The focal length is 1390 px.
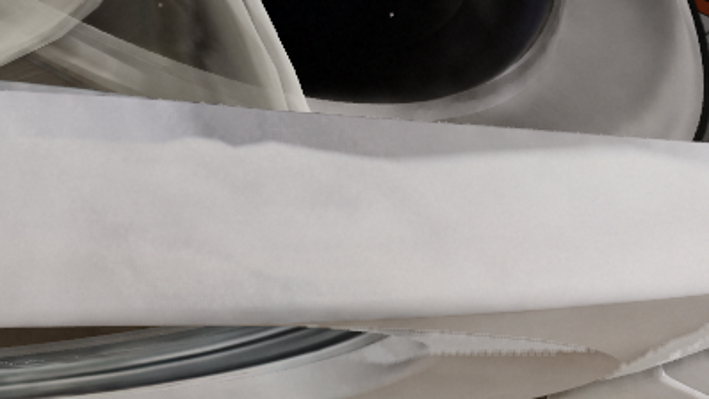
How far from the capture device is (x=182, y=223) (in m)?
0.240

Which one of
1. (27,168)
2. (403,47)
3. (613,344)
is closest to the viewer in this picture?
(27,168)

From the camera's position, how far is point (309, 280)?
0.820 ft

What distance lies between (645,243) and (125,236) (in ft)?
0.356

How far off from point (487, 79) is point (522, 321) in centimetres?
23.3

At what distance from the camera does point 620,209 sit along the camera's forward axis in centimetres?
28.1

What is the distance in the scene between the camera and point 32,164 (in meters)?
0.227

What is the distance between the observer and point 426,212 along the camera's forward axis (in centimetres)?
26.3

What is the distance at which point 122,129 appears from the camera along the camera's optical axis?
23.6cm

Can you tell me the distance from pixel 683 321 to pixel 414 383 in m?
0.172

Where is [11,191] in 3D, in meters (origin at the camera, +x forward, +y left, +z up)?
(0.225, 0.056, 0.001)

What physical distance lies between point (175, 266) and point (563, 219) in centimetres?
8.1

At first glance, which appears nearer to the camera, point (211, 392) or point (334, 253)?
point (334, 253)

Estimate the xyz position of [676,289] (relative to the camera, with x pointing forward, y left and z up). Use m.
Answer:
(0.285, -0.064, -0.018)

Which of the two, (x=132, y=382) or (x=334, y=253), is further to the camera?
(x=132, y=382)

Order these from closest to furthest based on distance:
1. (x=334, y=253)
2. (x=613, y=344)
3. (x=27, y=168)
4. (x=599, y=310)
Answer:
(x=27, y=168)
(x=334, y=253)
(x=599, y=310)
(x=613, y=344)

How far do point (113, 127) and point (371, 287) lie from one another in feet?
0.185

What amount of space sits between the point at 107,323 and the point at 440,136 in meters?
0.076

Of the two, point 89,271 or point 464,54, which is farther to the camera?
point 464,54

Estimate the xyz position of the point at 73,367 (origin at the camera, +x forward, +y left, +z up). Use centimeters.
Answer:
(60.1, 12.3, -7.4)

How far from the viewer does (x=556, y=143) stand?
0.911ft

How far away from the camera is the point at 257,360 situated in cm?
55.1

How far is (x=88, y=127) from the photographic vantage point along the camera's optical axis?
0.233 meters
